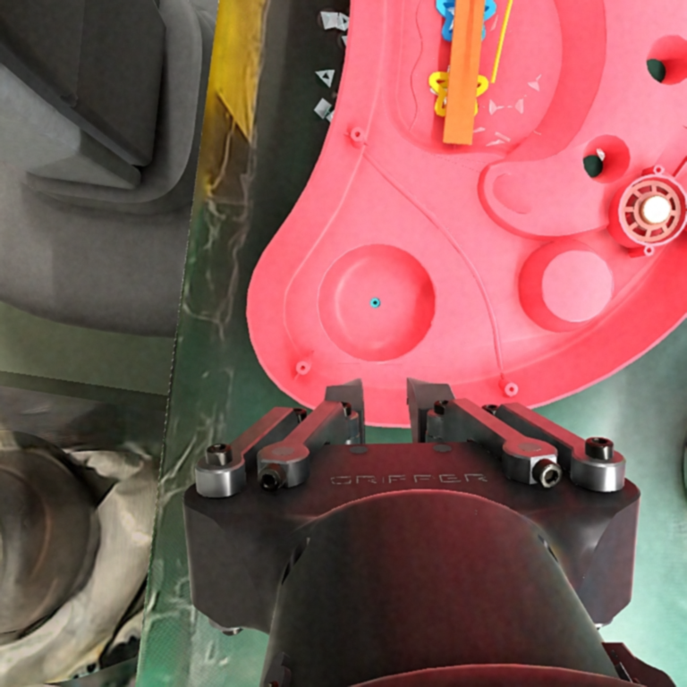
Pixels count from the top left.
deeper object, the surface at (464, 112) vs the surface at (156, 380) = surface at (156, 380)
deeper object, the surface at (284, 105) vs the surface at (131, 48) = surface at (131, 48)
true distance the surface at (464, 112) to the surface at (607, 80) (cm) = 6.4
